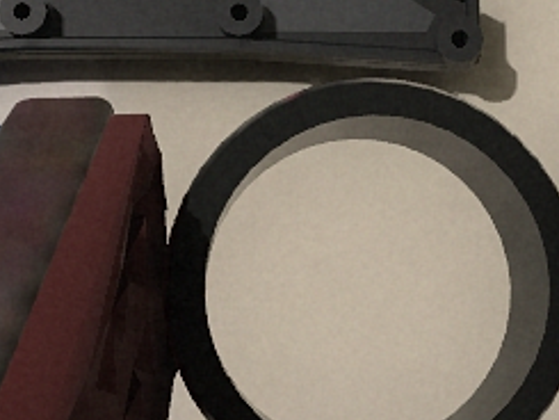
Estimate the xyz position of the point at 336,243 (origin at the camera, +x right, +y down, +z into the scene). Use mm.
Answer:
(7, 4, 146)

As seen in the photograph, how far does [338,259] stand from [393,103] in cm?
7.8

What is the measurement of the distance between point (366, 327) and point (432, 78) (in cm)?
3.0

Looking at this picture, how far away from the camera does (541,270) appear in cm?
6.9

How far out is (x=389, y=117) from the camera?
6.8cm

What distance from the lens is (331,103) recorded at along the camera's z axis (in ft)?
0.222

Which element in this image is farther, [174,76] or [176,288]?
[174,76]

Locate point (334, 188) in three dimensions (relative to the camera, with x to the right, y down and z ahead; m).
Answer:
(0.006, -0.002, 0.147)

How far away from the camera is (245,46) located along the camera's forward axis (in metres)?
0.143

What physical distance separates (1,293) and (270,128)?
21 millimetres

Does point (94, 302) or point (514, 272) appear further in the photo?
point (514, 272)

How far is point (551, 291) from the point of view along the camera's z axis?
67 millimetres

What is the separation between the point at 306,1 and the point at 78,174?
8.7cm

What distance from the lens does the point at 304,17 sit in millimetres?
144

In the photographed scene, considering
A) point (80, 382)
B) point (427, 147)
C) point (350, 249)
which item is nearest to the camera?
point (80, 382)

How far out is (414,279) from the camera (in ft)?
0.474

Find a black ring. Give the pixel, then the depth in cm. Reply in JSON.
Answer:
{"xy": [320, 110], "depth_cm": 6.8}

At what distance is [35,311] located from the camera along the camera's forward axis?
0.051m
